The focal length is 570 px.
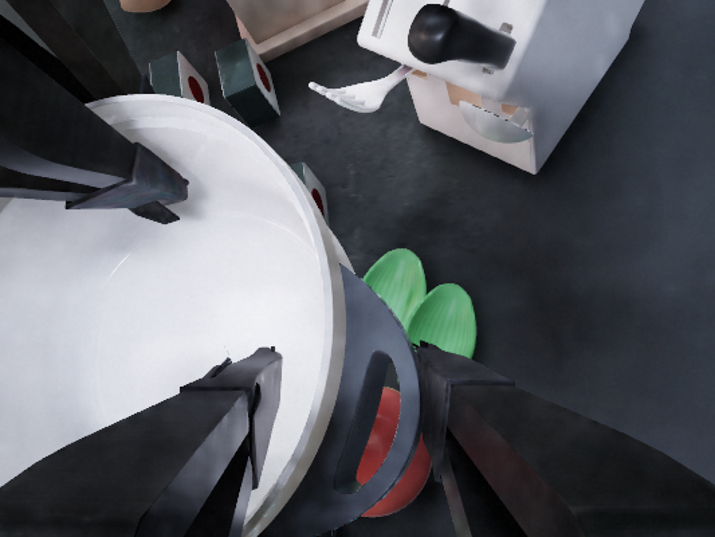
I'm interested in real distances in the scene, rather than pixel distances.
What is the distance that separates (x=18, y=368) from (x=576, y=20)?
23.5 cm

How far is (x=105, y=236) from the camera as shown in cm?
18.8

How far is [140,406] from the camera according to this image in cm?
18.1

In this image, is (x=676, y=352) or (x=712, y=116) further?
(x=712, y=116)

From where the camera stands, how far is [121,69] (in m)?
0.146

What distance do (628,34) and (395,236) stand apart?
158 mm

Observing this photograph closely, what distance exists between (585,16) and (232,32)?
24.7cm

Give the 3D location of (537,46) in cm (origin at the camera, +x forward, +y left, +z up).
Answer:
(20.9, -6.5, 8.0)

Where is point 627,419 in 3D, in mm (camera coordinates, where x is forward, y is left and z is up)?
(257, -119, -67)

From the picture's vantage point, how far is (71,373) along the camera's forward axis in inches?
7.34

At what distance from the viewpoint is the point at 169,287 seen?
0.616 feet

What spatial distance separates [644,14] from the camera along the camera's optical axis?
1.024 feet

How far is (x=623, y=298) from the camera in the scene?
10.72 inches

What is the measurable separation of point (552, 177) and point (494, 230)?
40mm

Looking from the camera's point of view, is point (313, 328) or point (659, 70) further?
point (659, 70)

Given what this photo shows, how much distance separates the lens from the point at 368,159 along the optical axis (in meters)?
0.333

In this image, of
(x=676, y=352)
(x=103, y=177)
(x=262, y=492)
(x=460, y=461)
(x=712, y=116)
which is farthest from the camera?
(x=712, y=116)
